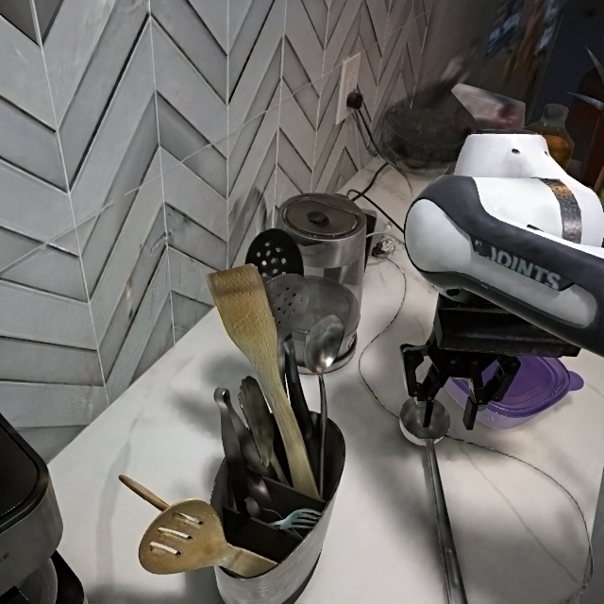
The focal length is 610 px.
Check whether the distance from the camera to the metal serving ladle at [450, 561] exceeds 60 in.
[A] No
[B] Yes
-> [A] No
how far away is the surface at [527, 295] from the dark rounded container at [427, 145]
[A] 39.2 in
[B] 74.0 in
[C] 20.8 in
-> [A] 39.2 in
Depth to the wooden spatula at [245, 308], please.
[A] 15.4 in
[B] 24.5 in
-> [B] 24.5 in
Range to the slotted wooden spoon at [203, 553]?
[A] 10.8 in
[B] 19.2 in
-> [B] 19.2 in
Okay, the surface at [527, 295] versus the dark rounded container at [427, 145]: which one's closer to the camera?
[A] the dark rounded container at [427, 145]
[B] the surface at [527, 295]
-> [B] the surface at [527, 295]
